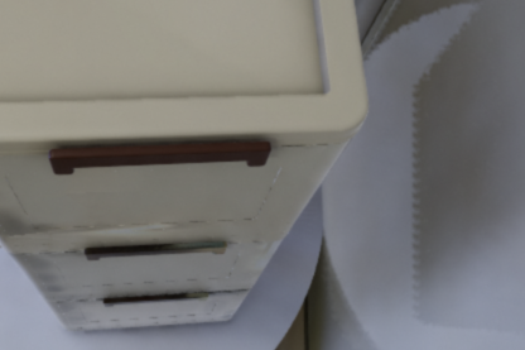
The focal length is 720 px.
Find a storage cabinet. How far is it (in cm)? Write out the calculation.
Location: (104, 273)
Opposite edges: (26, 277), (266, 264)
Size in the image = sqrt((266 - 26)**2 + (277 - 264)**2) = 240 px
Physical size ~ 26.9 cm
Depth = focal length * physical size / size in the image = 720 * 26.9 / 240 = 80.7 cm
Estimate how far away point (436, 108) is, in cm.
80.8
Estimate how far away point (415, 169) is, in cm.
86.3
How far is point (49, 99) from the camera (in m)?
0.456
